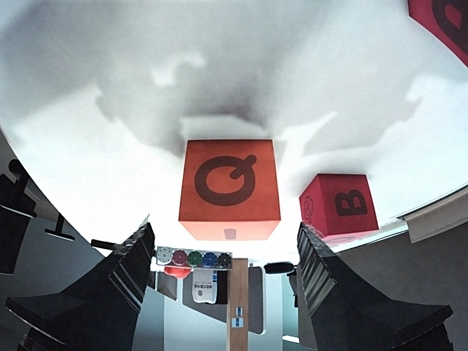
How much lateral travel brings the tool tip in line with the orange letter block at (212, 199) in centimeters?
Left 0.5 centimeters.

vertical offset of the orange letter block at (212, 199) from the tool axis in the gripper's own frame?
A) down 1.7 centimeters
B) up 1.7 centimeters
B

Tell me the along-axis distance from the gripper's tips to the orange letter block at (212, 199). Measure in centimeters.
0.6 centimeters.

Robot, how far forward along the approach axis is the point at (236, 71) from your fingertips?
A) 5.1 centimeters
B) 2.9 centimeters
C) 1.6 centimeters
C

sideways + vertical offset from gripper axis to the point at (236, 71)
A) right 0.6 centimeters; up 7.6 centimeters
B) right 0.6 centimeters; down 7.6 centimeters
A

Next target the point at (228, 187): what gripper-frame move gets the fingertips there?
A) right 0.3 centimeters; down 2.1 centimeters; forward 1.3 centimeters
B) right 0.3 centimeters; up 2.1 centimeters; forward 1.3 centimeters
B

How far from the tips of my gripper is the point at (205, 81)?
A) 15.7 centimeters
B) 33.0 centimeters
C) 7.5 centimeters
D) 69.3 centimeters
C

